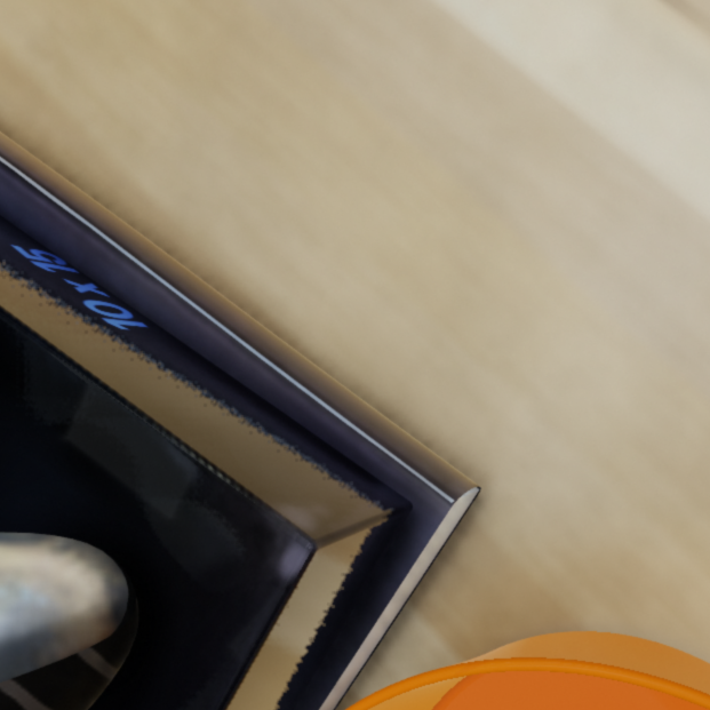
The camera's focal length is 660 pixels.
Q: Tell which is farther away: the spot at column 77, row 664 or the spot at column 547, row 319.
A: The spot at column 547, row 319.
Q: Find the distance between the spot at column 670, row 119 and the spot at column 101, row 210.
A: Around 5.2 inches.
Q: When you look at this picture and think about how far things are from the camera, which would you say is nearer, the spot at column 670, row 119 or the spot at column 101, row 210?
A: The spot at column 670, row 119.
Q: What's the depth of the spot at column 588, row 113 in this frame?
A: Around 5.3 inches.
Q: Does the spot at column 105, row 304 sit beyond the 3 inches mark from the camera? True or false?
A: True.
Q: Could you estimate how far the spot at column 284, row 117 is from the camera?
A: Around 6.6 inches.
